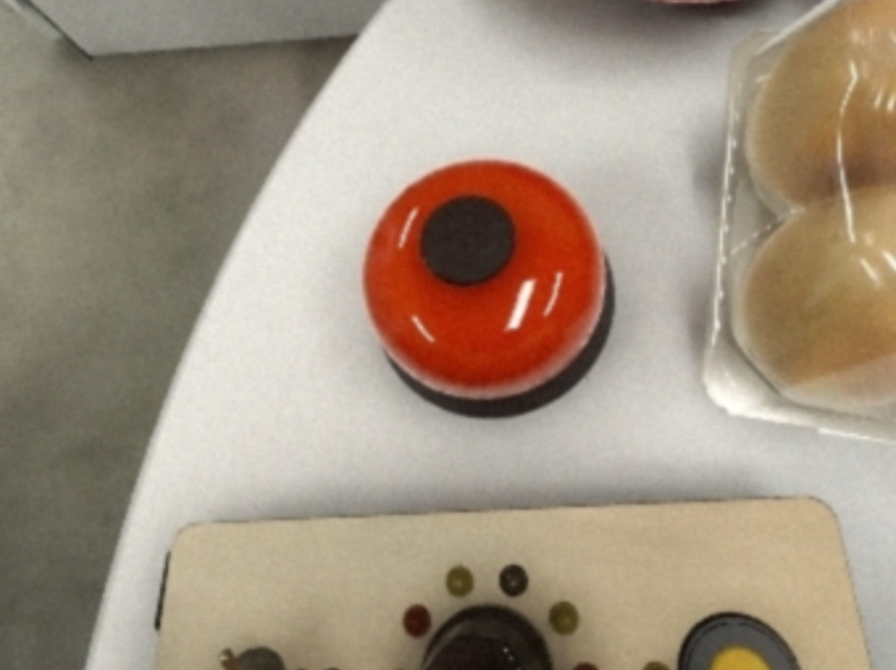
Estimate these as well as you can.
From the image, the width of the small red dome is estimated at 0.06 m.
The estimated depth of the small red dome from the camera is 0.14 m.
